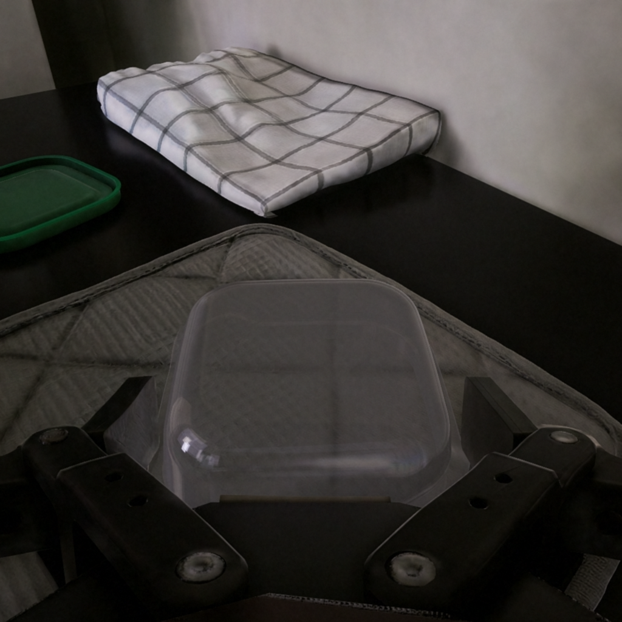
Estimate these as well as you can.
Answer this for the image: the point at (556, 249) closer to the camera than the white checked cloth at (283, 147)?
yes
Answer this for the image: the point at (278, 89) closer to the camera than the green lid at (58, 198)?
no
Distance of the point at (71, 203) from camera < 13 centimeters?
no
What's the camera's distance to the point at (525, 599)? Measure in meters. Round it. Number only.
0.07
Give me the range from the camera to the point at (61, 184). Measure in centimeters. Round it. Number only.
33
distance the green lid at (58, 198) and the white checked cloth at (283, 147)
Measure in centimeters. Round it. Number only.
13
